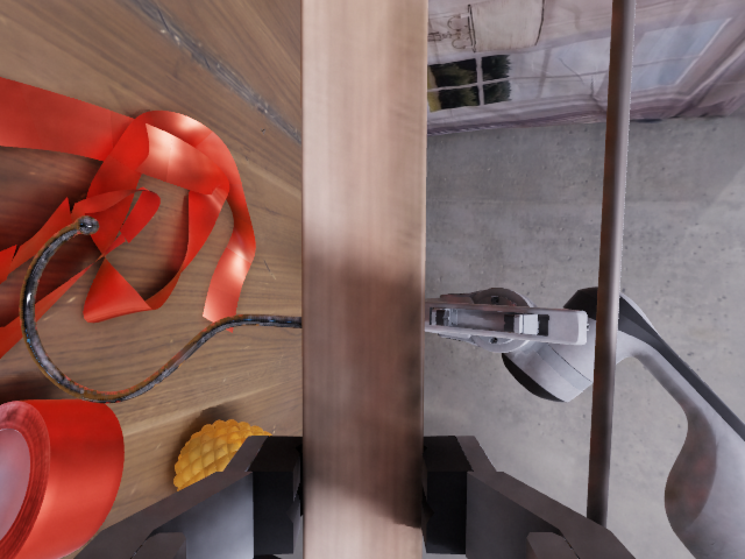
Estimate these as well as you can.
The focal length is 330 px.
[request] Say the move that gets the fingers lined up with the red ribbon @ (212,177).
[1] 15.0 cm left, 13.6 cm down [2] 15.0 cm left, 13.6 cm up [3] 15.0 cm right, 13.6 cm down [4] 15.0 cm right, 13.6 cm up
[reply] [2]
[request] How far is the red ribbon @ (212,177) beyond where the jaws currently end, along the gripper axis?
[1] 6.3 cm [2] 3.2 cm [3] 23.9 cm [4] 12.2 cm
[reply] [3]
